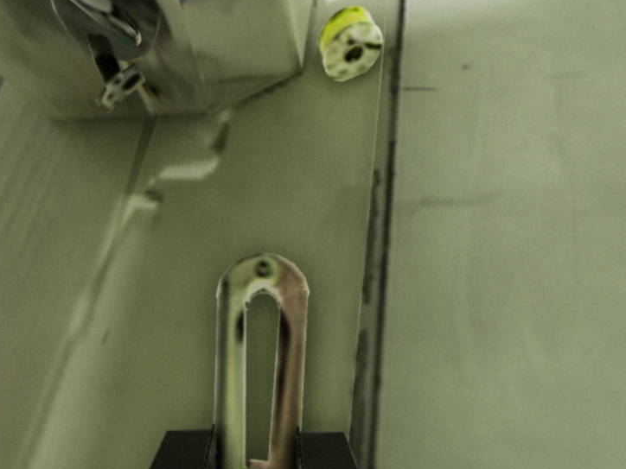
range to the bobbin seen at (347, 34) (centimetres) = 13.7
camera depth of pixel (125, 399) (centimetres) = 10.6
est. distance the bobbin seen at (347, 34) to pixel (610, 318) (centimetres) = 11.1
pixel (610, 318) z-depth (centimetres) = 10.6
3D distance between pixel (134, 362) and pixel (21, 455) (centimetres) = 4.5
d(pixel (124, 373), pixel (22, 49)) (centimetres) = 11.5
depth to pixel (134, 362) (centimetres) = 11.1
